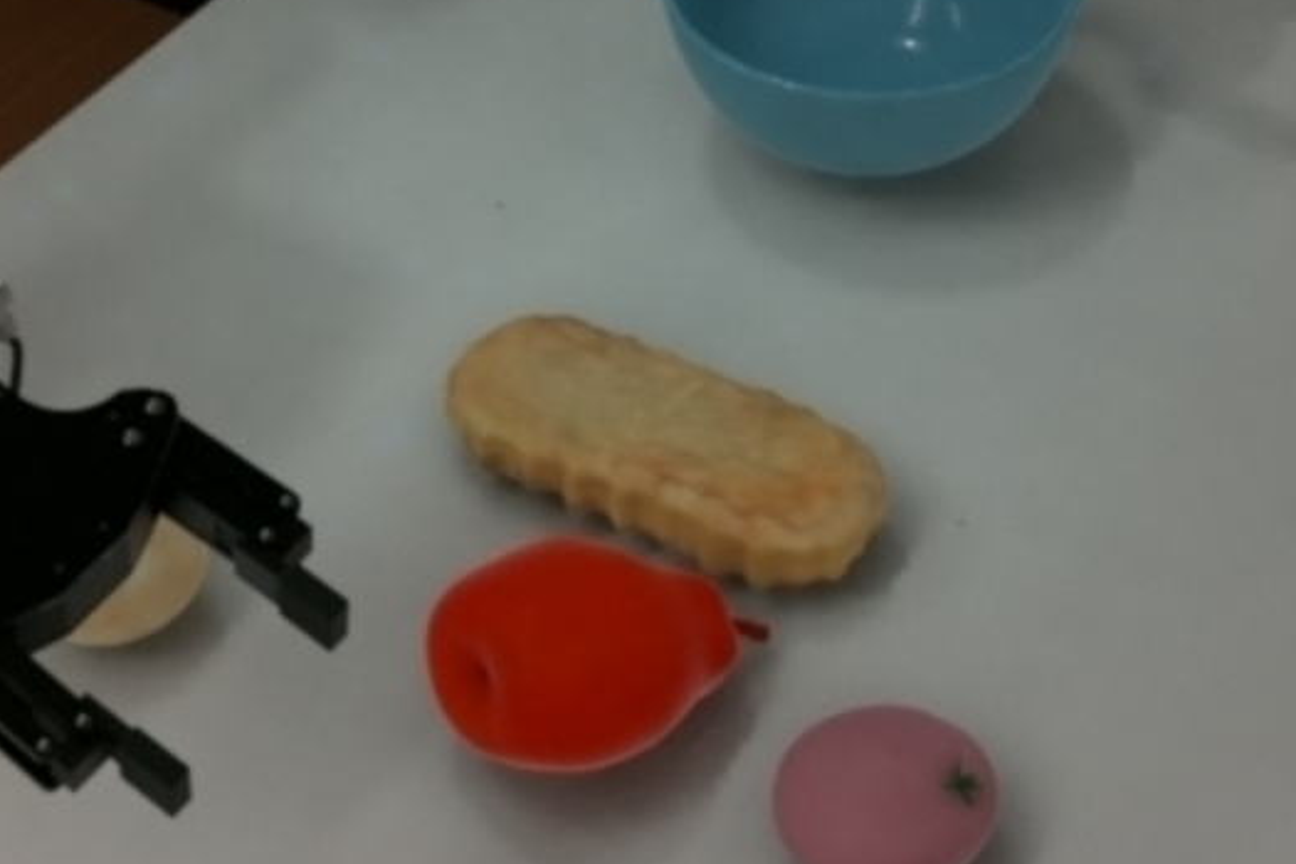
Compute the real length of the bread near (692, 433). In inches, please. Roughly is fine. The true length of the bread near (692, 433), not its pixel size, is 6 inches.
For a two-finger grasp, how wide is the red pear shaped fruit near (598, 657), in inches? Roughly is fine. The breadth of the red pear shaped fruit near (598, 657) is about 3 inches.
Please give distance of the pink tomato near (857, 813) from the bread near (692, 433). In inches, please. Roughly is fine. The distance from the pink tomato near (857, 813) to the bread near (692, 433) is 7 inches.
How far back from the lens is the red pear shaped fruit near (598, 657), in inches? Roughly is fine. Seen from the camera, the red pear shaped fruit near (598, 657) lies at a depth of 34 inches.
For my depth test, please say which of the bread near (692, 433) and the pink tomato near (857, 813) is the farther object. Given the bread near (692, 433) and the pink tomato near (857, 813), the farther one from the lens is the bread.
